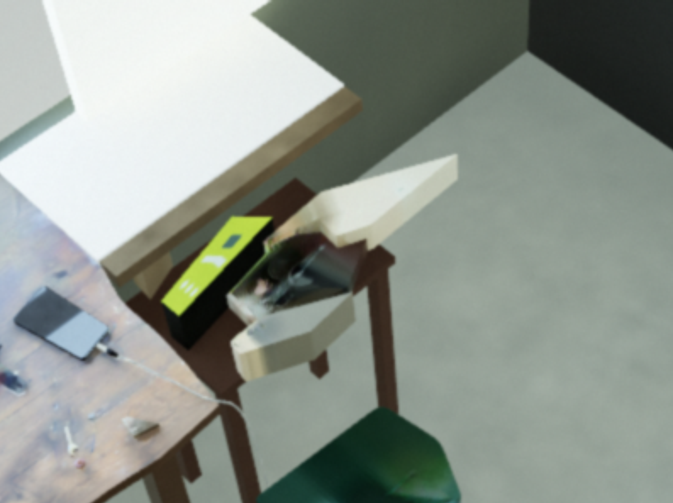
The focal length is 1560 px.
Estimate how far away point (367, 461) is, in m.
2.740
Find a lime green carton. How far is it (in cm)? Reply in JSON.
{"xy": [187, 309], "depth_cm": 261.4}
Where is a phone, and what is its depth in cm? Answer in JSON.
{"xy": [46, 309], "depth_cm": 256.9}
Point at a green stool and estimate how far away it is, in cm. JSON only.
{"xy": [382, 469], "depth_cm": 273.0}
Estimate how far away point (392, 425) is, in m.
2.782
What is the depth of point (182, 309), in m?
2.608
